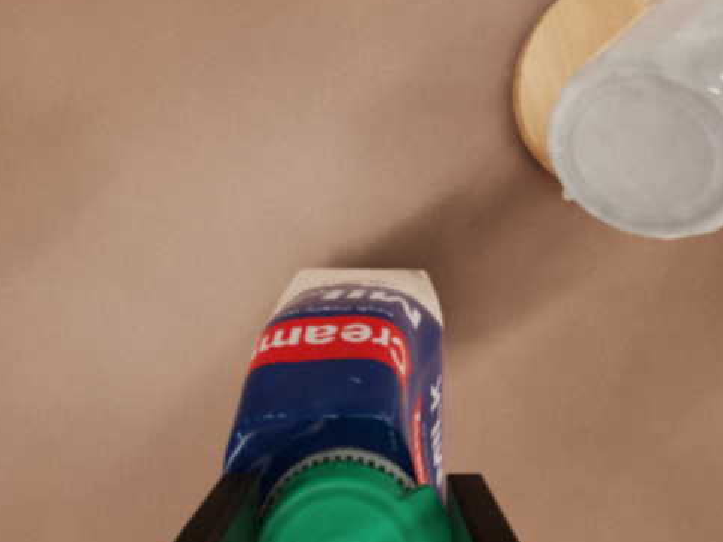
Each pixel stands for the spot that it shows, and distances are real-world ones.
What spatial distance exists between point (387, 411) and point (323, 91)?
0.784ft

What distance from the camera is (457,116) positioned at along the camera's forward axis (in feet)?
0.938

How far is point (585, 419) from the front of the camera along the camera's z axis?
1.056ft

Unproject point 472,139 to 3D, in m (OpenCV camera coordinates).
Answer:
(0.071, -0.084, 0.288)

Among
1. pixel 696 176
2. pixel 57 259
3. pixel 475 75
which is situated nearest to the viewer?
pixel 696 176

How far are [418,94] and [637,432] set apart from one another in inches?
11.02

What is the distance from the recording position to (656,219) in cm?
15.0

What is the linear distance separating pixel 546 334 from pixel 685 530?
7.49 inches

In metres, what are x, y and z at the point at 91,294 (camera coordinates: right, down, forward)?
(-0.180, 0.015, 0.308)

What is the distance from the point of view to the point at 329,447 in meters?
0.093

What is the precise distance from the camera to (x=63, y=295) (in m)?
0.309

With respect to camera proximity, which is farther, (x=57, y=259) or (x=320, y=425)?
(x=57, y=259)

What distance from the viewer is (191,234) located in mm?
301

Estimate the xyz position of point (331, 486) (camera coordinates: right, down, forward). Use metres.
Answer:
(-0.005, 0.038, 0.082)

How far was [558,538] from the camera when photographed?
33.9 centimetres

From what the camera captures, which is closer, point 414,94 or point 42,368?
point 414,94

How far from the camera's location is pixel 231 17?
10.90 inches

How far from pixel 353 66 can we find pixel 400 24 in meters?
0.038

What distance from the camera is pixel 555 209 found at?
0.971ft

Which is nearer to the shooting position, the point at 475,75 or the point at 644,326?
the point at 475,75

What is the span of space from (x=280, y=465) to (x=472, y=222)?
0.769ft

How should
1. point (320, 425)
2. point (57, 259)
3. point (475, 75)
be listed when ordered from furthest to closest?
point (57, 259)
point (475, 75)
point (320, 425)

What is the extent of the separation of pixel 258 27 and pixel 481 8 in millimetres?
136
